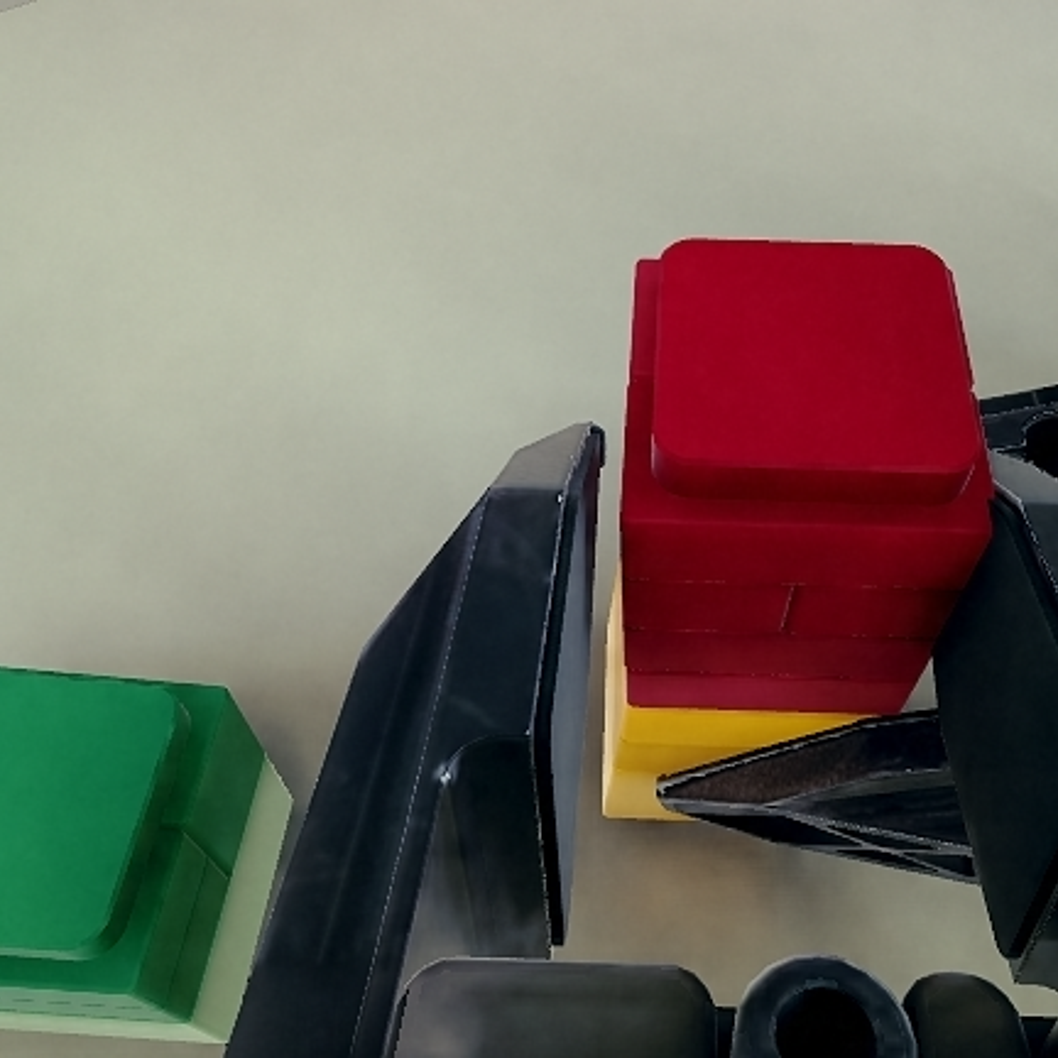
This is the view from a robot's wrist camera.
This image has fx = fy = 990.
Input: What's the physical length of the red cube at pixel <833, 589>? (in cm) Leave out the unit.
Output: 5.0
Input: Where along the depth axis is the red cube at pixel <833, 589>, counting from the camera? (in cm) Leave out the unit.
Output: 8.9
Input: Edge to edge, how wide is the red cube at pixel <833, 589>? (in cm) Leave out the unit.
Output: 3.1
